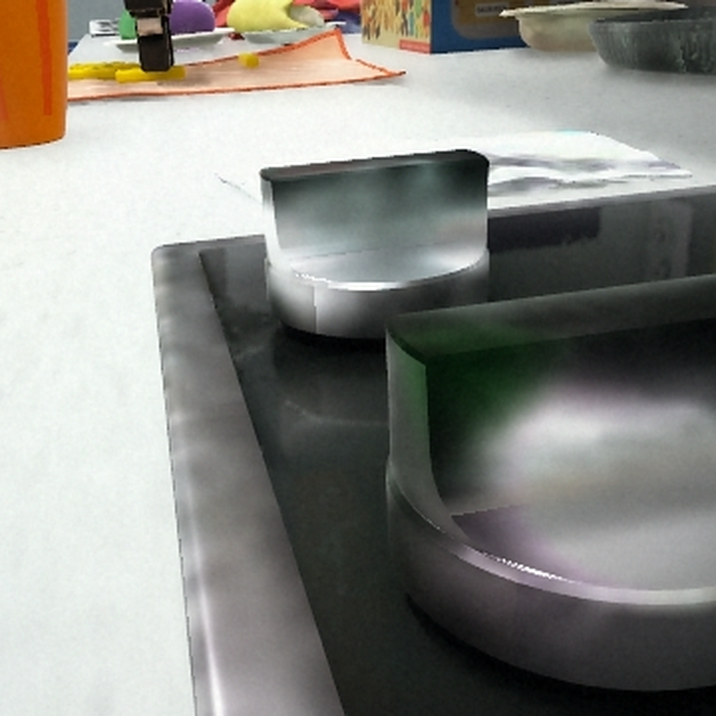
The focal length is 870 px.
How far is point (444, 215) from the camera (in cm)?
14.8
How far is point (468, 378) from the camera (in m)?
0.069
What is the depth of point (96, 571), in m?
0.100
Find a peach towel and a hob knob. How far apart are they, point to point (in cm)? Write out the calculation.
Peach towel: pixel (309, 56), depth ≈ 83.5 cm
Hob knob: pixel (627, 516), depth ≈ 7.2 cm
Difference in the image plane ≈ 30.3 cm
Depth difference = 83.5 - 7.2 = 76.3 cm
Distance = sqrt(difference in the image plane^2 + depth difference^2) = sqrt(30.3^2 + 76.3^2) = 82.1 cm
